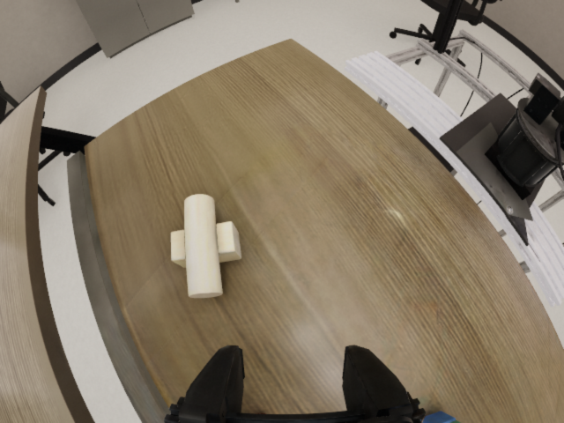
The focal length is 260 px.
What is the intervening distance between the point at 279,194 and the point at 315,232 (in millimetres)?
55

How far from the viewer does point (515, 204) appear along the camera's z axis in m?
0.25

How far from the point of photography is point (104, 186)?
0.971 ft

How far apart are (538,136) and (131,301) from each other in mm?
487

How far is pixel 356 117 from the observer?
31.5 cm

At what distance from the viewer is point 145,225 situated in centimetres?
26.9

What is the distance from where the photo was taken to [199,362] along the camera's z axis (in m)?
0.21

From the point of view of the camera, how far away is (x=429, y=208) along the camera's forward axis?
0.850 feet

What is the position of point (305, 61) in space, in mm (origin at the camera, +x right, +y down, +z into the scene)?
(37, -238, 371)

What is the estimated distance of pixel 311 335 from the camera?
217 mm

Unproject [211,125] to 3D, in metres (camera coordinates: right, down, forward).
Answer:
(-0.091, -0.112, 0.322)

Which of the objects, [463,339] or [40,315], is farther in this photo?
[463,339]

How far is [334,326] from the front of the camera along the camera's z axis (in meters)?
0.22

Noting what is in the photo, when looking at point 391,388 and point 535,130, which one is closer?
point 391,388

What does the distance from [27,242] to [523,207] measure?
522mm

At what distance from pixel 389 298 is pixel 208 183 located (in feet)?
0.73

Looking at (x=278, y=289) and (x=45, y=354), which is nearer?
(x=45, y=354)
